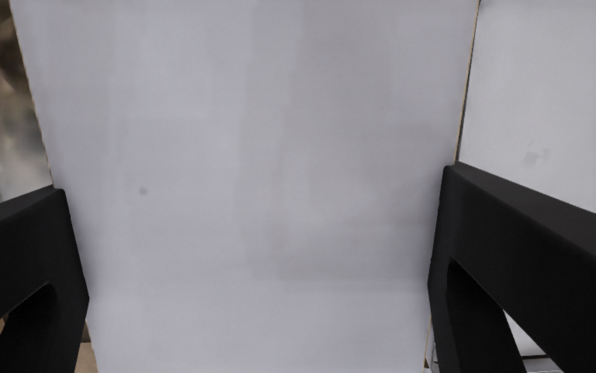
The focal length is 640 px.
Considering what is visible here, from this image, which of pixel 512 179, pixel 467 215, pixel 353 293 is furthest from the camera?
pixel 512 179

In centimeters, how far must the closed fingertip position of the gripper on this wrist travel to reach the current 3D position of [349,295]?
1.7

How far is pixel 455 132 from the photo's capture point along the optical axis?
7.6 cm

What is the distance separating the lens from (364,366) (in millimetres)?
97

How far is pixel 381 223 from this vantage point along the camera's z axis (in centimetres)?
8.3

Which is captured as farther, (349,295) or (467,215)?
(349,295)

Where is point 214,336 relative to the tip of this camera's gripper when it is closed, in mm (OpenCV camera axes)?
(-6, 18, 4)

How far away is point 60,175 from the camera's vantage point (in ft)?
0.259

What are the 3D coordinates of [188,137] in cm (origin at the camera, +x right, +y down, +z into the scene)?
(-1.3, -0.6, 7.6)

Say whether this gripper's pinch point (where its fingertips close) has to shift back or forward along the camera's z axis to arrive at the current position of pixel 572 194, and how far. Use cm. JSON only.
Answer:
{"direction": "forward", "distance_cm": 6.2}

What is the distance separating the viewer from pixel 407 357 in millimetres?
96

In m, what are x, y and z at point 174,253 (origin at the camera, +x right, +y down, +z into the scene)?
(-0.016, 0.009, 0.086)

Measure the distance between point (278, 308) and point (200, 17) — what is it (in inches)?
1.66

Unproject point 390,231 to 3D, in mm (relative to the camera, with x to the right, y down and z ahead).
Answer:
(12, 6, 84)

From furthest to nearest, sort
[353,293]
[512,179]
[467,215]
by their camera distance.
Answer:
[512,179] → [353,293] → [467,215]

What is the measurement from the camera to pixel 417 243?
85mm

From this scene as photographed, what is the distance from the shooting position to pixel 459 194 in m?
0.071

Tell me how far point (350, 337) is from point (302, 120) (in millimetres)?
36

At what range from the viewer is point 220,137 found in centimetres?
7.6

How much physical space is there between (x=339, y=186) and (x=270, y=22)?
22mm

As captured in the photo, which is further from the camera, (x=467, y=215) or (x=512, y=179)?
(x=512, y=179)

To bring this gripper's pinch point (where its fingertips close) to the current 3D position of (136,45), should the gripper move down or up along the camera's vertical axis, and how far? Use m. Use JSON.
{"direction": "up", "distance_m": 0.019}

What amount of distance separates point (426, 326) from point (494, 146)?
0.210ft

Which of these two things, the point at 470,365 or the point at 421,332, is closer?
the point at 470,365

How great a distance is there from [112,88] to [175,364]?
0.045 m

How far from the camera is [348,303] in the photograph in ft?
0.296

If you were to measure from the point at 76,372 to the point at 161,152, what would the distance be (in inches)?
4.73
